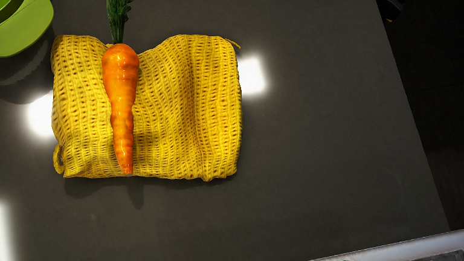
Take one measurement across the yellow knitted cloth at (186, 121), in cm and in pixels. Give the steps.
Actual size ≈ 17.2 cm
Edges: (186, 179), (187, 35)
Size in pixels = sqrt((187 - 186)^2 + (179 - 35)^2) = 144 px
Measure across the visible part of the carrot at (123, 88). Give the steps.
Actual size ≈ 3.2 cm
Edges: (104, 88), (136, 88)
Size in pixels = 136 - 104 = 32 px
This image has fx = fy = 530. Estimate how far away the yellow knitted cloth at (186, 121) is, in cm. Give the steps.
Depth = focal length * actual size / size in pixels = 530 * 17.2 / 144 = 63.3 cm
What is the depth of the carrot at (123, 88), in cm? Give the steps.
Depth = focal length * actual size / size in pixels = 530 * 3.2 / 32 = 53.0 cm
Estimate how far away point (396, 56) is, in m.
1.789
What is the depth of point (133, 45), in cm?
63.6
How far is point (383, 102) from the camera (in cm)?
68.2
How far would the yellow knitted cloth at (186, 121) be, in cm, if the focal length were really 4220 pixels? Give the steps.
Depth = focal length * actual size / size in pixels = 4220 * 17.2 / 144 = 504.1 cm
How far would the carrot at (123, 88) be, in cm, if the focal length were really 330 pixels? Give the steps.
Depth = focal length * actual size / size in pixels = 330 * 3.2 / 32 = 33.0 cm
